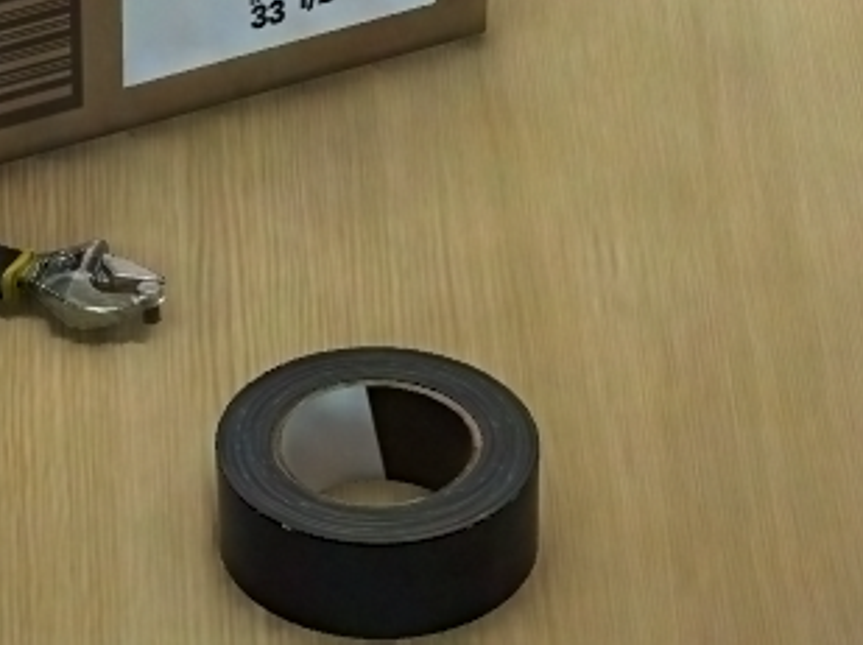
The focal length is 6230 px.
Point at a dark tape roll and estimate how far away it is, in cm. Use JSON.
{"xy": [439, 551], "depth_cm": 239.8}
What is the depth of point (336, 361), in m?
2.49
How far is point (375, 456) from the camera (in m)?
2.50
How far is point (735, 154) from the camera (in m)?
2.69
